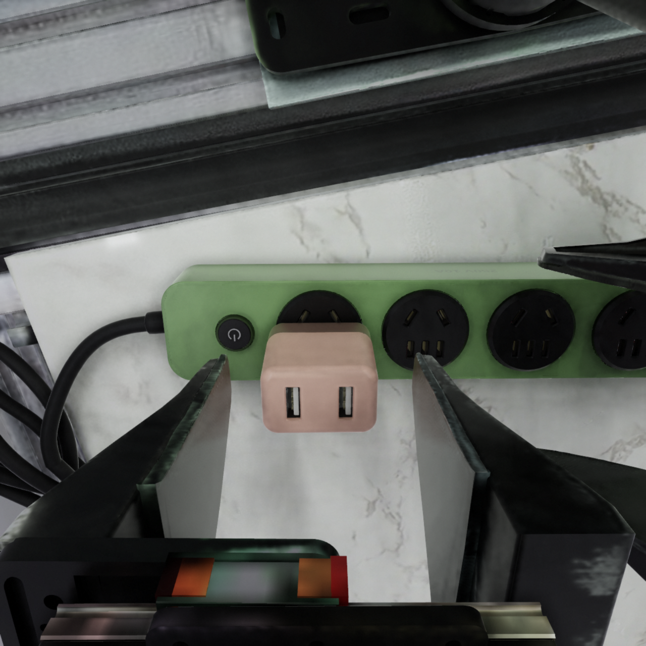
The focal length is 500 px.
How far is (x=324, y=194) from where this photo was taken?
8.79 inches

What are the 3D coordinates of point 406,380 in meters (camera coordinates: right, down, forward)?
(0.042, 0.029, 0.254)

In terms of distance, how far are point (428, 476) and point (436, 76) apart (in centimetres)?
16.7

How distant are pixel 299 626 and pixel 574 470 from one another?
0.158 meters

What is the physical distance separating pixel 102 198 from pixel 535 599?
229mm

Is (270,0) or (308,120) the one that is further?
(308,120)

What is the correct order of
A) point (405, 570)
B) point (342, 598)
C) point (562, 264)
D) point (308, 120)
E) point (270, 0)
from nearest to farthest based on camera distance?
point (342, 598), point (562, 264), point (270, 0), point (308, 120), point (405, 570)

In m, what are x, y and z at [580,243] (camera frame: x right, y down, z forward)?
(0.118, -0.037, 0.231)

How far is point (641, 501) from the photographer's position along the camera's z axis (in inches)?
6.98

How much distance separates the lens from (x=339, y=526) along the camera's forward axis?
0.936 ft

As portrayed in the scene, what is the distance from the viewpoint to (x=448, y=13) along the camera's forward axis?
0.625ft

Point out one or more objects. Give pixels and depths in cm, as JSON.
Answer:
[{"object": "black power cord", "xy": [103, 337], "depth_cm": 22.7}, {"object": "pink dual usb charger", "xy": [313, 378], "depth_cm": 16.8}]

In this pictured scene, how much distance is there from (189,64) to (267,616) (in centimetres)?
20.3

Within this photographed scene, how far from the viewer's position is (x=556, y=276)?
8.26 inches

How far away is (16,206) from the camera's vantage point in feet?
0.773

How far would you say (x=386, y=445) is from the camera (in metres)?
0.267

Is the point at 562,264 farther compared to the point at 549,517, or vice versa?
the point at 562,264

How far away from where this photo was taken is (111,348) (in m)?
0.248
